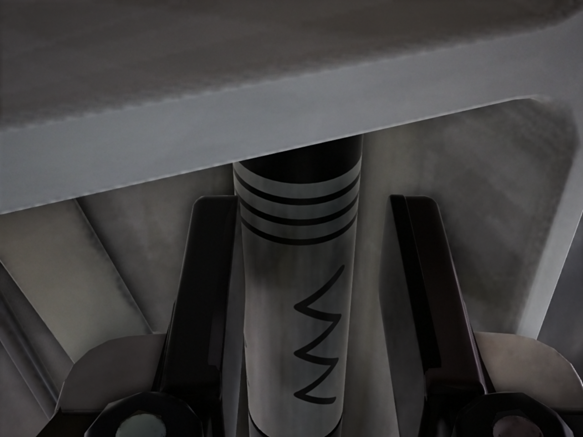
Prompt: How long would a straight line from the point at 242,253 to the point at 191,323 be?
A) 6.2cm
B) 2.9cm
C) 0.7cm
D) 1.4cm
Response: B)

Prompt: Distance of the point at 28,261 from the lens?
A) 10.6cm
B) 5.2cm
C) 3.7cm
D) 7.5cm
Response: A)

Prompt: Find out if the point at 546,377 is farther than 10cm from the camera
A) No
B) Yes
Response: A)

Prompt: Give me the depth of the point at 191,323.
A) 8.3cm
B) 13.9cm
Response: A)

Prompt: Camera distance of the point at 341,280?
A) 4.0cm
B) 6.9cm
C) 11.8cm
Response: C)

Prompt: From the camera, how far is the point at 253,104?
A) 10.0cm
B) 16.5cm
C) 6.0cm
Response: C)

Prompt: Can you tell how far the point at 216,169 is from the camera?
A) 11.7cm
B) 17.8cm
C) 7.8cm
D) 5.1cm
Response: A)

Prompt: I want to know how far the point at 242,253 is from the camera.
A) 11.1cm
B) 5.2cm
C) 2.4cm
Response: A)

